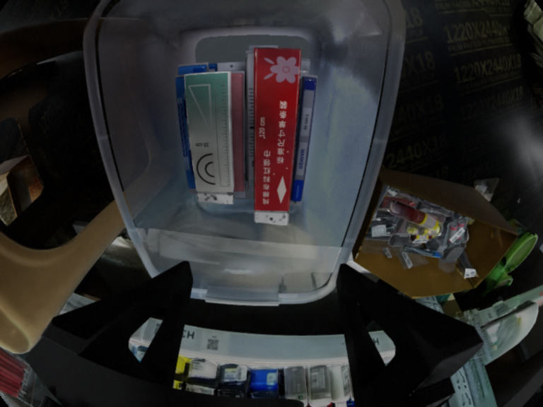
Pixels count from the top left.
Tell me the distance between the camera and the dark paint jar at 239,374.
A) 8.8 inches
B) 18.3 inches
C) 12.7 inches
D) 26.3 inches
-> C) 12.7 inches
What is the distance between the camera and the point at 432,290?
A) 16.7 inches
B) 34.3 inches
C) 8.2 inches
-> A) 16.7 inches
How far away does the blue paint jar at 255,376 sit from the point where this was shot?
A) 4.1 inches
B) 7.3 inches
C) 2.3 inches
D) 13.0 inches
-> D) 13.0 inches
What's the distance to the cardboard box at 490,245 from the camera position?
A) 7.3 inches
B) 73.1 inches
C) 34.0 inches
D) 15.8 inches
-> D) 15.8 inches
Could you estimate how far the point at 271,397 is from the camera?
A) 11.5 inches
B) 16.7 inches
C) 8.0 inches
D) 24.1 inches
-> A) 11.5 inches
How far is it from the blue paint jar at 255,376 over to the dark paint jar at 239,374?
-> 1.2 inches.
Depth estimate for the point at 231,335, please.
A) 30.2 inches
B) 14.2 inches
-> B) 14.2 inches
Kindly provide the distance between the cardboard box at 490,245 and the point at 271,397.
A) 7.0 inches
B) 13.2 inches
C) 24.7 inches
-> C) 24.7 inches
